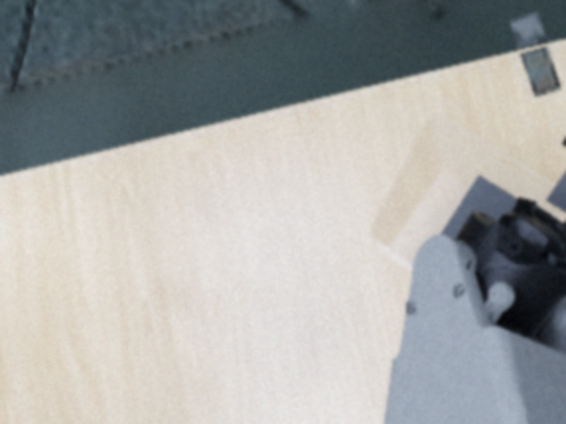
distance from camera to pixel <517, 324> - 61.8 cm
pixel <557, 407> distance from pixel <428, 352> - 6.3 cm
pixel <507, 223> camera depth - 62.5 cm
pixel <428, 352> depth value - 59.7 cm
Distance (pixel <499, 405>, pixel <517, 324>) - 7.3 cm
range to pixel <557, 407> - 56.9 cm
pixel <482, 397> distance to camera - 56.3 cm
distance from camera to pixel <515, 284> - 61.1 cm
